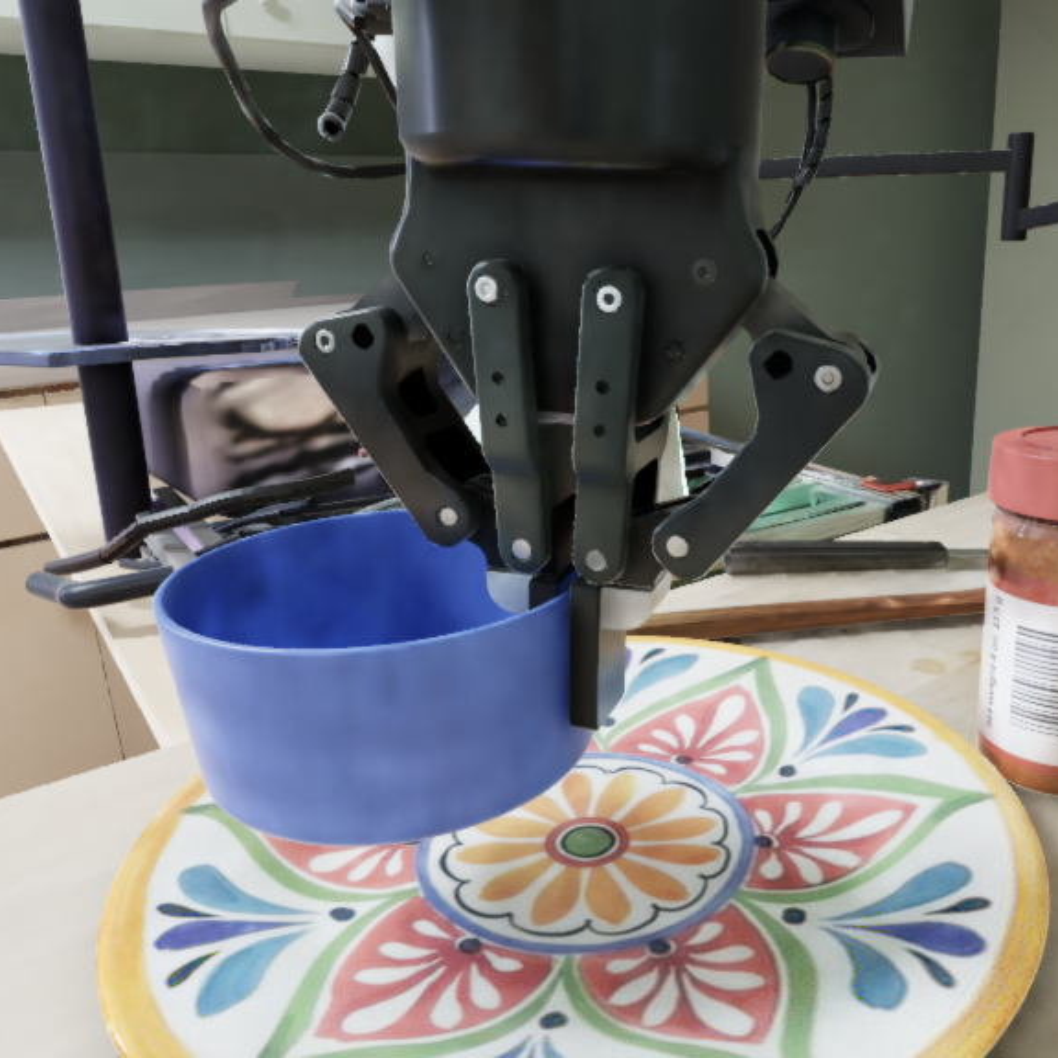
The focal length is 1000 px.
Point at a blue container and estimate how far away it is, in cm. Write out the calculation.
Location: (438, 715)
Edge pixels: (182, 711), (569, 646)
Apparent size = sqrt((569 - 182)^2 + (711 - 646)^2) = 392 px
Physical size: about 8.6 cm
Distance = focal length * physical size / apparent size = 1000 * 8.6 / 392 = 21.9 cm
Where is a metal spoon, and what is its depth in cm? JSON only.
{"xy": [799, 551], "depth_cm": 54.7}
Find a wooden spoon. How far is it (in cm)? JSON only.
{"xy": [680, 625], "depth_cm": 45.9}
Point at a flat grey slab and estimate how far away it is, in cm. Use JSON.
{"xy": [236, 340], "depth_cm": 73.1}
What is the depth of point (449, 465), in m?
0.246
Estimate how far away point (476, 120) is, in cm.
17.4
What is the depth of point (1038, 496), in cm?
30.7
